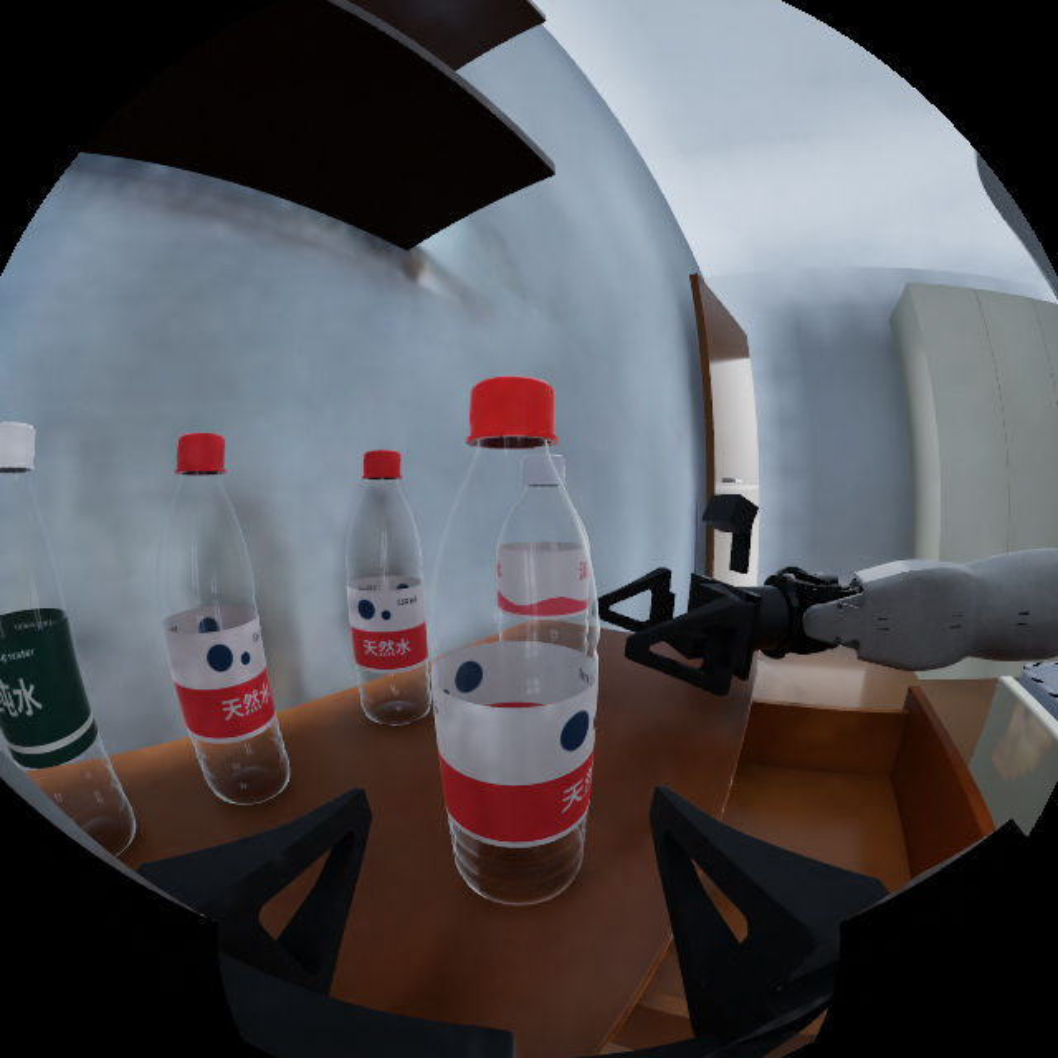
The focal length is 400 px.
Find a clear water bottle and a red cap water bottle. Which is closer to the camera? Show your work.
Clear water bottle: pixel (495, 756), depth ≈ 11.8 cm
Red cap water bottle: pixel (202, 509), depth ≈ 16.3 cm
Depths: 11.8 < 16.3
Answer: clear water bottle
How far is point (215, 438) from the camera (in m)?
0.17
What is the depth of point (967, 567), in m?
0.20
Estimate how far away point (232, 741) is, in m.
0.16
